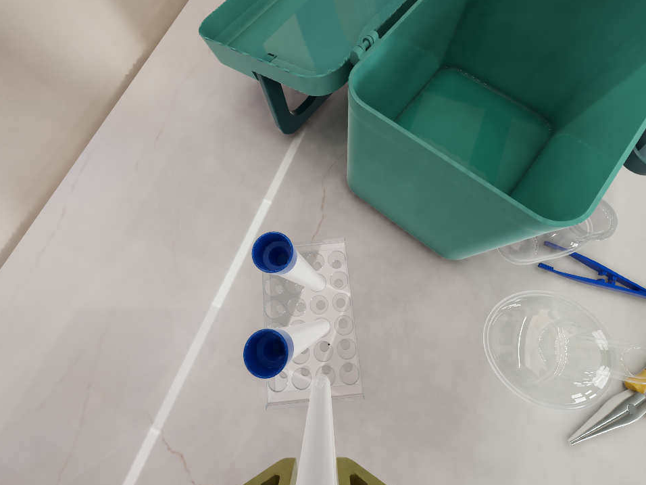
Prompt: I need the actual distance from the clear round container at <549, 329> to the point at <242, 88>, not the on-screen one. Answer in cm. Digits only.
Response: 38.4

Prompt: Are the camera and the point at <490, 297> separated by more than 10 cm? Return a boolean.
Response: true

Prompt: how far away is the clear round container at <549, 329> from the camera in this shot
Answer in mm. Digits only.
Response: 183

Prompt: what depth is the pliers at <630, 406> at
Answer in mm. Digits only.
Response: 201

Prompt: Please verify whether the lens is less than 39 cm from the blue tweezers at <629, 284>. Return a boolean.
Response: true

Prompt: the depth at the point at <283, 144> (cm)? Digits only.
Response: 29.2

